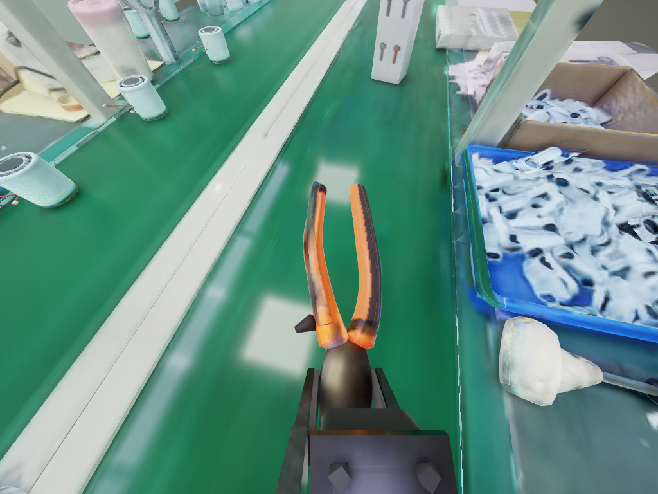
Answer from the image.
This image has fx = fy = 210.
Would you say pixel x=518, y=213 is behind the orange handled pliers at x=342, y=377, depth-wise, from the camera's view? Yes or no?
Yes.
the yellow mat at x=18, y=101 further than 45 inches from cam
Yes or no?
No.
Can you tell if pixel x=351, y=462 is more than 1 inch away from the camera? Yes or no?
Yes.
